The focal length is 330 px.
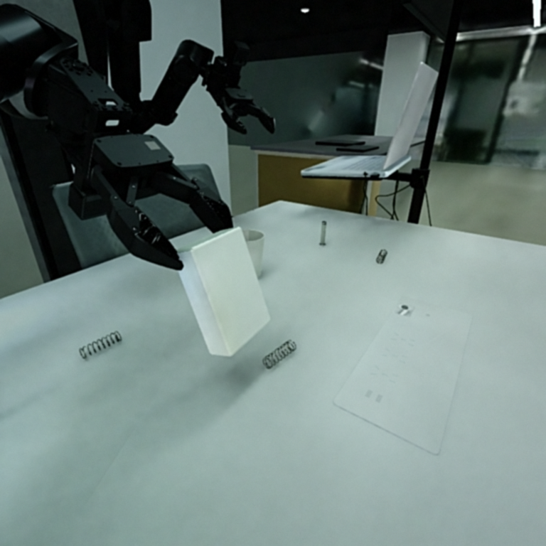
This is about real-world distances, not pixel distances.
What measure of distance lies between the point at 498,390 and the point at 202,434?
339 millimetres

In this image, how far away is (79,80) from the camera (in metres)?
0.354

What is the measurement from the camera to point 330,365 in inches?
16.39

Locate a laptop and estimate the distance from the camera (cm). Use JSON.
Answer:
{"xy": [376, 168], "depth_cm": 91.3}

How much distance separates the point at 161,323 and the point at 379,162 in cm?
83.0

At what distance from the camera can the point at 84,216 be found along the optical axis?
1.475ft

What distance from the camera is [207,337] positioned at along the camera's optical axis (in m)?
0.354

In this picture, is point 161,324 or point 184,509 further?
point 161,324

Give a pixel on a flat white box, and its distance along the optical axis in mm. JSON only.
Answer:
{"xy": [227, 286], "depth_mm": 349}

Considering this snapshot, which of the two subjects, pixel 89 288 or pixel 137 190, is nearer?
pixel 137 190

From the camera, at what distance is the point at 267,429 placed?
0.332m

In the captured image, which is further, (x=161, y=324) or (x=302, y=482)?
(x=161, y=324)

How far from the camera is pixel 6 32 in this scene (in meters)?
0.349

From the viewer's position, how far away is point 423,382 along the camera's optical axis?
1.278ft

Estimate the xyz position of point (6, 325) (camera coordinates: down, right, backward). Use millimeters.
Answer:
(79, -401, -489)

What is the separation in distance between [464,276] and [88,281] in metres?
0.729

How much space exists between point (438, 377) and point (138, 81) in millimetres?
1111

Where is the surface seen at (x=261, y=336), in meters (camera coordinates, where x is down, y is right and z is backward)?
(0.092, -0.017, -0.470)

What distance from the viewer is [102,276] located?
0.638 meters
